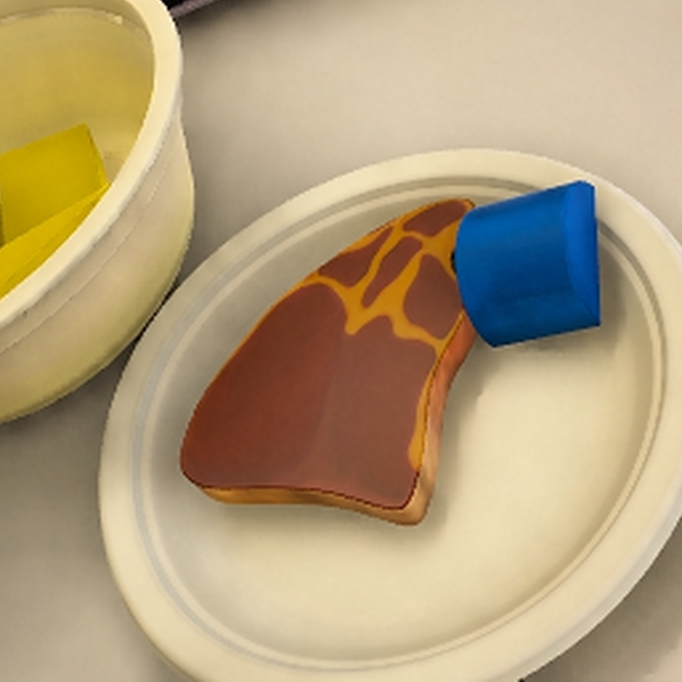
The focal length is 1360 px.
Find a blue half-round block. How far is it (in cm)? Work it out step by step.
Position in the image: (537, 253)
Edges: (456, 280), (597, 251)
Apparent span = √((597 − 456)² + (280 − 251)²) = 144 px
True span ≈ 3.3 cm
Depth = focal length × true span / apparent span = 1360 × 3.3 / 144 = 31.2 cm
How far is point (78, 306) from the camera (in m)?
0.34
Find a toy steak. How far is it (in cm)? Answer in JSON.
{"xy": [372, 436], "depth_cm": 31.0}
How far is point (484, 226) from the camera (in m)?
0.32
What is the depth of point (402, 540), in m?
0.30
